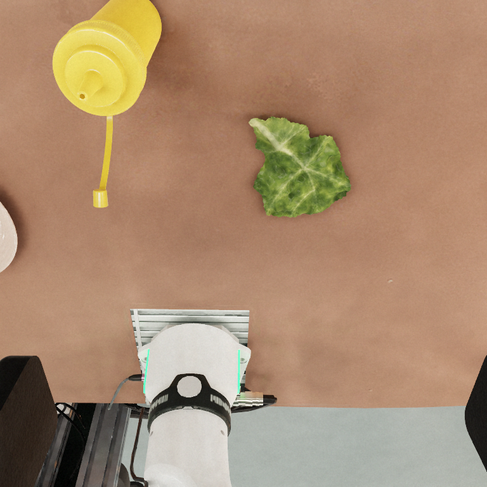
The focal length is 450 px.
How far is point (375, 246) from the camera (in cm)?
65.8
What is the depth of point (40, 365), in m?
0.09
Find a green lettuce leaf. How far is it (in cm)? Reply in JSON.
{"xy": [304, 174], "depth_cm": 56.8}
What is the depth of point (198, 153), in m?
0.56
